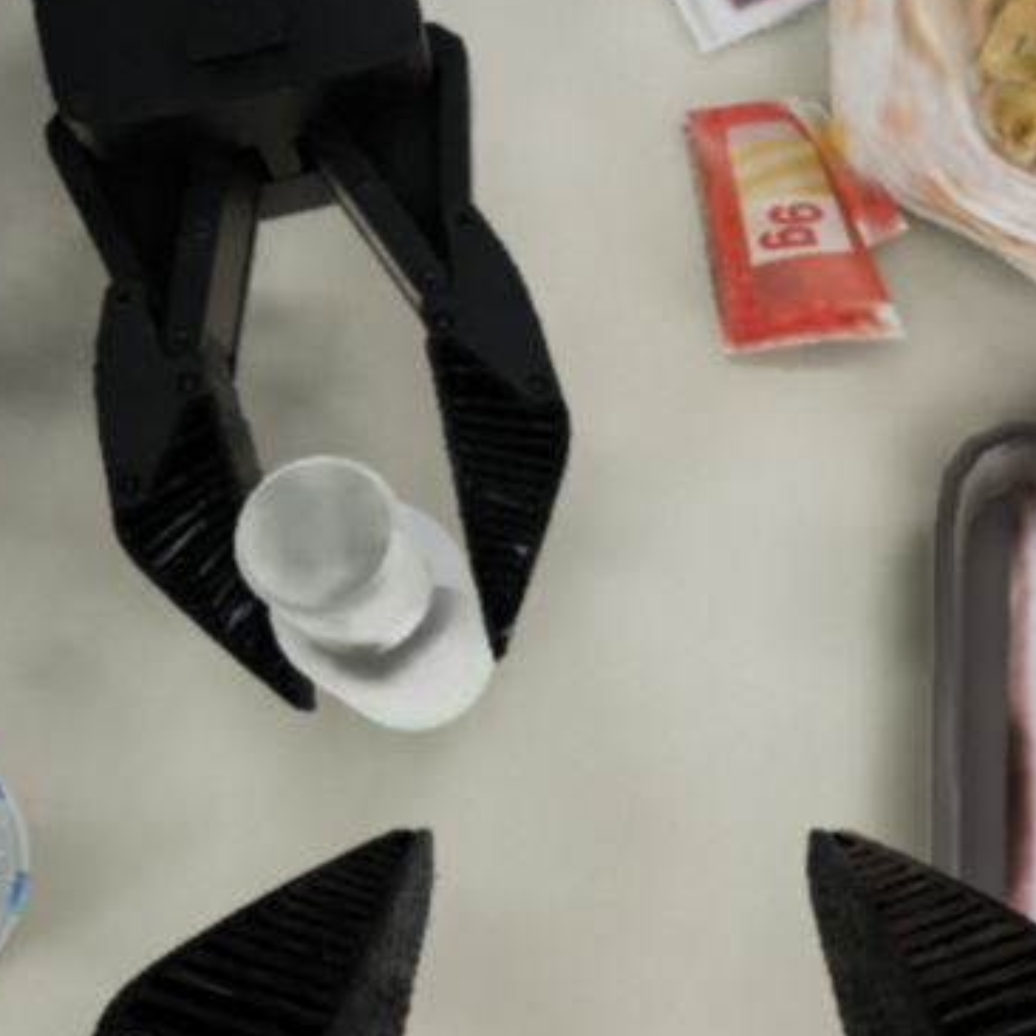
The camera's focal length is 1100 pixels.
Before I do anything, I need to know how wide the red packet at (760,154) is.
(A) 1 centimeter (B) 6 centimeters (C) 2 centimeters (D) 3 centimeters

B

